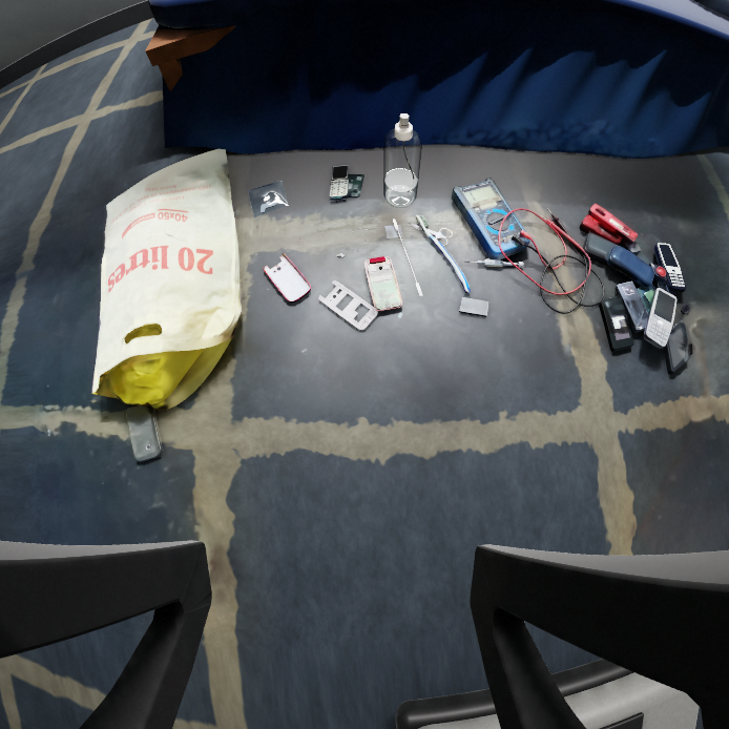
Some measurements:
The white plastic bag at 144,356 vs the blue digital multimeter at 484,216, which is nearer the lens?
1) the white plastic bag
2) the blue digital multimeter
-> 1
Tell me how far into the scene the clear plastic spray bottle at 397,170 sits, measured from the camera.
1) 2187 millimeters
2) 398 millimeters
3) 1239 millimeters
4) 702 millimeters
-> 4
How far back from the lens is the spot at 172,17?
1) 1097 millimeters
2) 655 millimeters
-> 2
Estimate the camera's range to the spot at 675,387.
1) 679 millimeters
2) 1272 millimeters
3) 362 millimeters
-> 1
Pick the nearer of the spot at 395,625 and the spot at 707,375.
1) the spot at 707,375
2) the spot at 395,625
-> 2
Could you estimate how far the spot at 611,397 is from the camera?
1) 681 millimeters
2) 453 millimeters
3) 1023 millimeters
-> 1
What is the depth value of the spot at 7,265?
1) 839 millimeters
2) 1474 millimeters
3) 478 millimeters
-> 1
